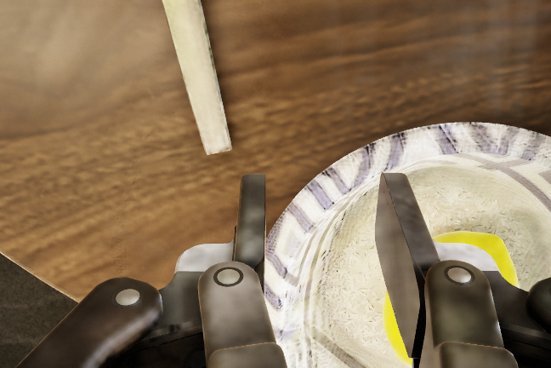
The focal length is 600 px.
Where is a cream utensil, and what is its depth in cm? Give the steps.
Position in the image: (191, 46)
Edge pixels: (182, 78), (215, 69)
Span in pixels = sqrt((215 - 182)**2 + (78 - 69)**2) = 34 px
Physical span ~ 1.3 cm
Distance = focal length * physical span / span in pixels = 600 * 1.3 / 34 = 22.9 cm
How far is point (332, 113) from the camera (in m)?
0.238
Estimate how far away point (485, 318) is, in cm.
10.6
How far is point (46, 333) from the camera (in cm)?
154.0
